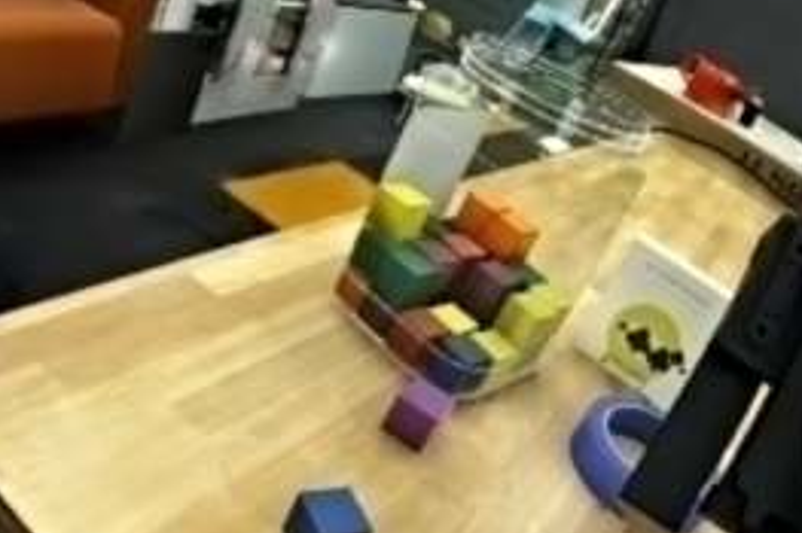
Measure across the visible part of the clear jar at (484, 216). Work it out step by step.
Physical size: about 14.2 cm
Edges: (387, 162), (591, 275)
Size in the image = sqrt((591 - 387)^2 + (275 - 162)^2) = 233 px
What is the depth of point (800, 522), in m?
0.174
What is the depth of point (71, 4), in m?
1.858
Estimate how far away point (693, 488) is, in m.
0.202
